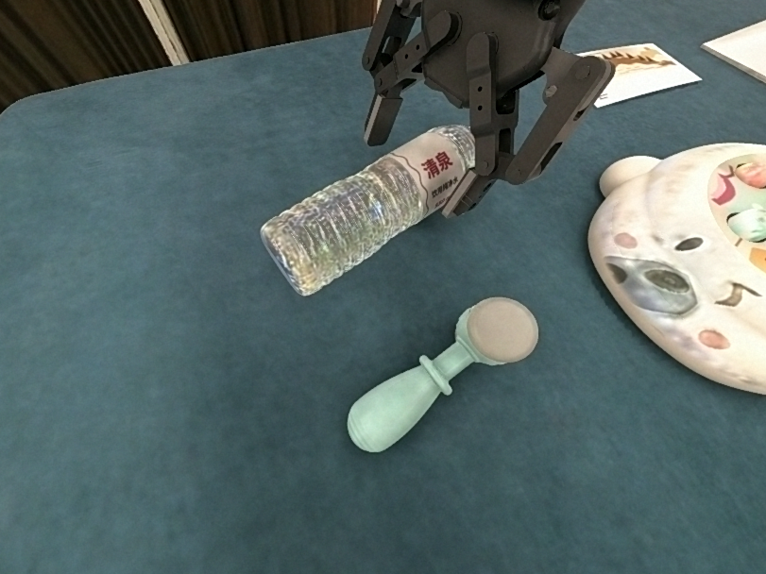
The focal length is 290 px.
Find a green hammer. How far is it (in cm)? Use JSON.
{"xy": [391, 412], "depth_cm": 16.7}
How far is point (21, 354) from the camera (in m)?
0.217
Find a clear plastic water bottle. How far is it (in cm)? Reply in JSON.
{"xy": [308, 254], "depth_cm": 18.8}
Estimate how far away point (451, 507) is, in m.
0.175
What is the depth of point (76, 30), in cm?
55.5
